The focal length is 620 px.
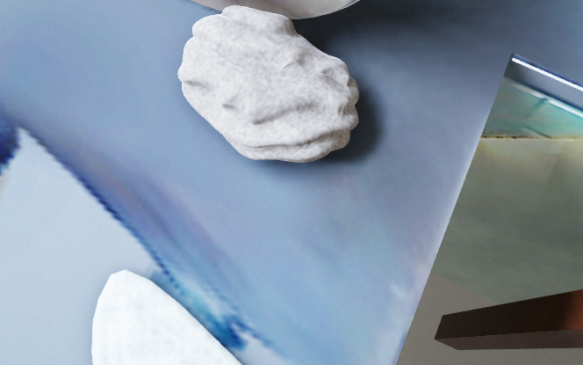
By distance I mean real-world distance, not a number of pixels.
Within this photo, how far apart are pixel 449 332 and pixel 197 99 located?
0.841 metres

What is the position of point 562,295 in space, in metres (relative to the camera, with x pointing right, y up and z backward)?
(0.335, -0.139, -0.765)

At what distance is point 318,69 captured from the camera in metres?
0.425

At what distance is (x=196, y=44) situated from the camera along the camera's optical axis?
433 mm

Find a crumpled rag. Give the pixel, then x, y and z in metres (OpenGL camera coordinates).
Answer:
[245,78], at (-0.030, 0.068, -0.410)

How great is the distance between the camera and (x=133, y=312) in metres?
0.399

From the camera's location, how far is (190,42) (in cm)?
43.8

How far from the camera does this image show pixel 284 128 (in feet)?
1.351

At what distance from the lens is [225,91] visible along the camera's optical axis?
41.4 centimetres

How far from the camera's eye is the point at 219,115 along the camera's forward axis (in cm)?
42.7

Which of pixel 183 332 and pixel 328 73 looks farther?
pixel 328 73

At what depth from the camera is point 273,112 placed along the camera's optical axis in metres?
0.410

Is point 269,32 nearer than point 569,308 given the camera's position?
Yes

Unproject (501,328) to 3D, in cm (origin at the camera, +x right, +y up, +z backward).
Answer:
(30.7, -21.2, -90.1)

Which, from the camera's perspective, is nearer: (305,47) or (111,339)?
(111,339)

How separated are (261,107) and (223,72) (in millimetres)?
36

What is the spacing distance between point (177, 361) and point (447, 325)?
0.856 m

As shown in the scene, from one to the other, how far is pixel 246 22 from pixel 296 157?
0.101 metres
